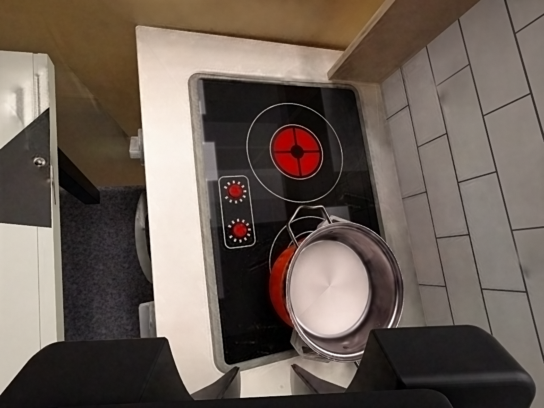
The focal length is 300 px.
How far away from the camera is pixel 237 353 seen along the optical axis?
0.250m

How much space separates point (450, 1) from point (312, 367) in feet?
1.084

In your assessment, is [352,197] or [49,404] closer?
[49,404]

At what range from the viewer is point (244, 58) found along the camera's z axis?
1.017 feet

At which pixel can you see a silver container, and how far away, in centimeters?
(343,303), 24.5 centimeters

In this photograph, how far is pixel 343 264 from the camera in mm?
251

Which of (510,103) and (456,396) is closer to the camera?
(456,396)

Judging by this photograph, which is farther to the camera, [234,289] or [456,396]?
[234,289]

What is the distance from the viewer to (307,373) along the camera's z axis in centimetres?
12.0

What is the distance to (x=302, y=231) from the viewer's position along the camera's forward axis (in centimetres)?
29.0

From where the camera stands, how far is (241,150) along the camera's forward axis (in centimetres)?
28.6

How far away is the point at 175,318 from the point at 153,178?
0.117m

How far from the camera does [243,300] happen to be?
0.260m

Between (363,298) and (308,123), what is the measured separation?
17.9 cm

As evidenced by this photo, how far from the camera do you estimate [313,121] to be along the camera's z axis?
1.043ft

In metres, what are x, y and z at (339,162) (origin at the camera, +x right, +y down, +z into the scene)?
(0.071, -0.043, 0.318)

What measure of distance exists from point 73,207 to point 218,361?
742 mm

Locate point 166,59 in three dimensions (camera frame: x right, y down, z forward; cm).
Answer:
(-9.9, -13.5, 28.3)
